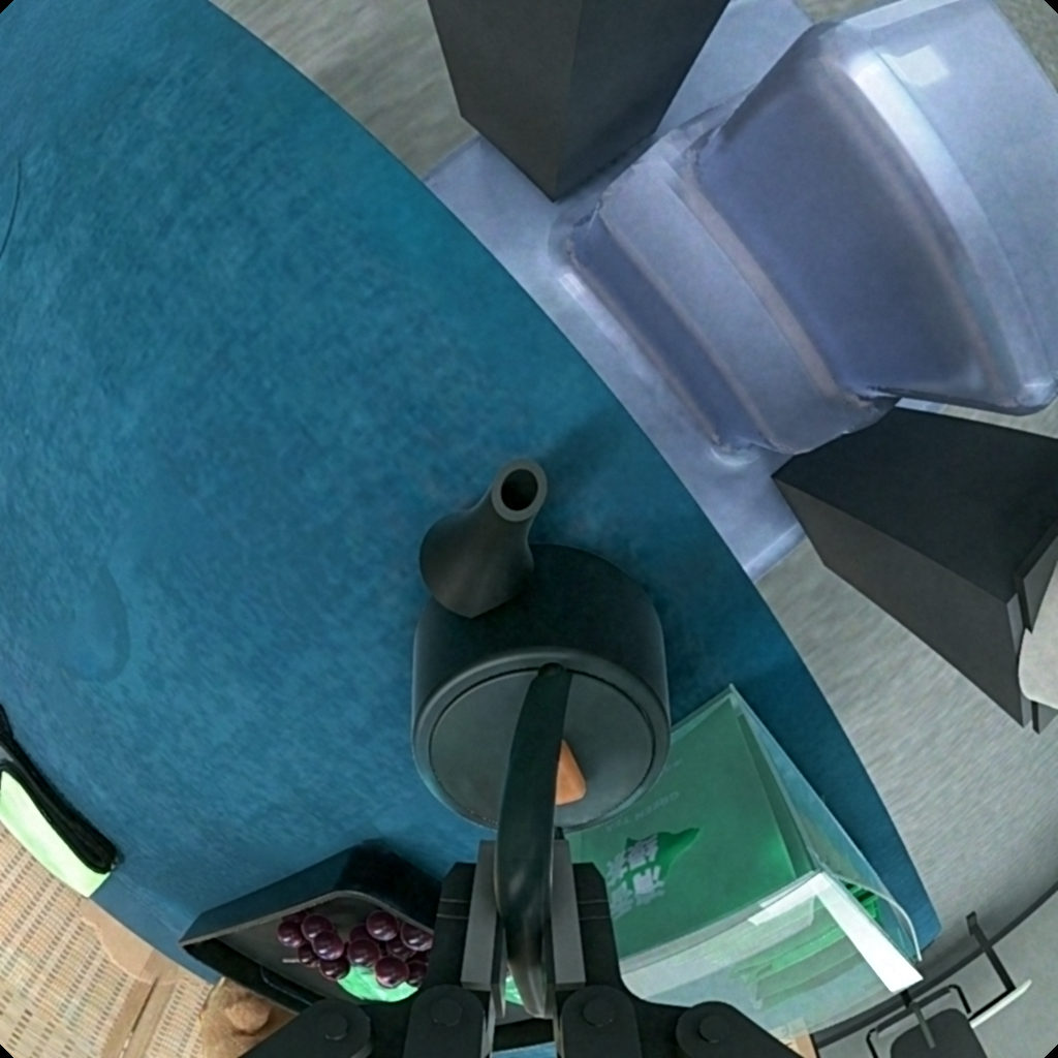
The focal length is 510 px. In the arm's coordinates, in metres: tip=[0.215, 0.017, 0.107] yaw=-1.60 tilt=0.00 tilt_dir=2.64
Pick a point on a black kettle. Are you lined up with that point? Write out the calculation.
Black kettle: at (512, 607)
Where the gripper would land: (525, 761)
Offset right in the picture ≈ -0.003 m
Offset up in the picture ≈ 0.040 m
Picture right, in the arm's axes = (cos(yaw), sin(yaw)) = (cos(-1.60), sin(-1.60)) = (-0.029, -1.000)
Picture up, in the arm's axes = (-sin(yaw), cos(yaw)) = (1.000, -0.029)
Move = offset right * picture right + offset up * picture up = -0.003 * (-0.029, -1.000) + 0.040 * (1.000, -0.029) = (0.040, 0.002) m
Target = tip + move = (0.215, 0.017) + (0.040, 0.002) = (0.255, 0.019) m
Length of the move = sqrt(0.040^2 + 0.002^2) = 0.040 m
Lined up (within 0.02 m)? 0.040 >= 0.02, so no
